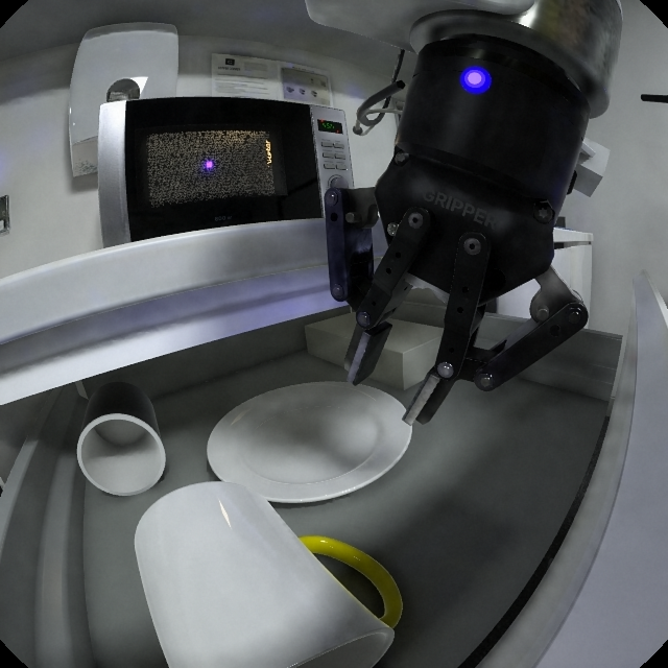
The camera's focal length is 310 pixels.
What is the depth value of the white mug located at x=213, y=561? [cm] Roughly 8.2 cm.
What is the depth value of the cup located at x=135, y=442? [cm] Roughly 28.1 cm.
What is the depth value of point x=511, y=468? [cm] Roughly 20.5 cm.
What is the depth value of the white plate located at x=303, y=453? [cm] Roughly 26.0 cm.
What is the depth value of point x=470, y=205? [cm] Roughly 10.8 cm.
